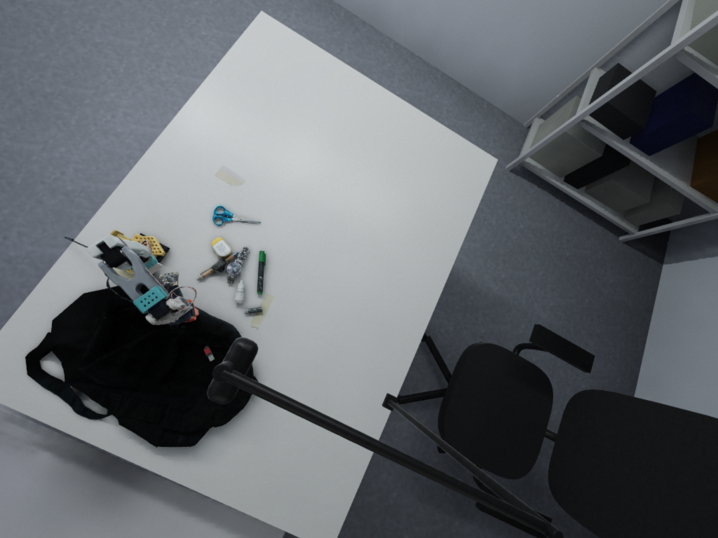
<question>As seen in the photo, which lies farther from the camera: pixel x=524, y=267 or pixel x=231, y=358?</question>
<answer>pixel x=524, y=267</answer>
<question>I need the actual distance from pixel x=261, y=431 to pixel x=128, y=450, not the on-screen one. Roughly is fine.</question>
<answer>0.3 m</answer>
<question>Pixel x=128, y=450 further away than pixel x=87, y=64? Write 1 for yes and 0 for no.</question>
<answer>0</answer>
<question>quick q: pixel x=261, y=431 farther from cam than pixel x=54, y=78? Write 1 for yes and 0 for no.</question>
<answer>0</answer>
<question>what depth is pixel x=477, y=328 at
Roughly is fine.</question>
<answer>1.8 m</answer>
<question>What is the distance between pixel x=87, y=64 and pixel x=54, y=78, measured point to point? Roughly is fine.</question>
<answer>0.2 m</answer>
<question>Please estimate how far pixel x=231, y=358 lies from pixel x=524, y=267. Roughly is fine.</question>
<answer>2.1 m</answer>
